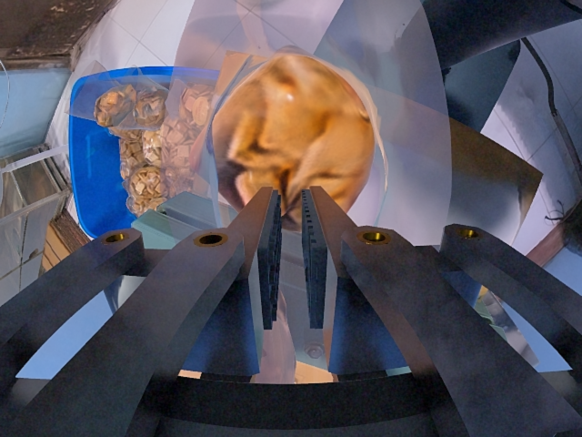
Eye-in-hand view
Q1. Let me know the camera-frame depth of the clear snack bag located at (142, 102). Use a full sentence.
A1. Seen from the camera, the clear snack bag located at (142, 102) lies at a depth of 536mm.

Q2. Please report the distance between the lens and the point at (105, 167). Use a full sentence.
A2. From where the picture was taken, the point at (105, 167) is about 816mm away.

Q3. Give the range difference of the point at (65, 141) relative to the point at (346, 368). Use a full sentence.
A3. The depth of the point at (65, 141) exceeds that of the point at (346, 368) by 1184mm.

